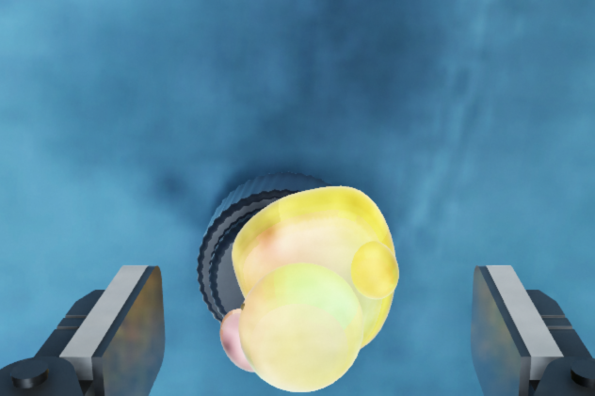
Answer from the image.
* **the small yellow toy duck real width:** 3.2 cm.
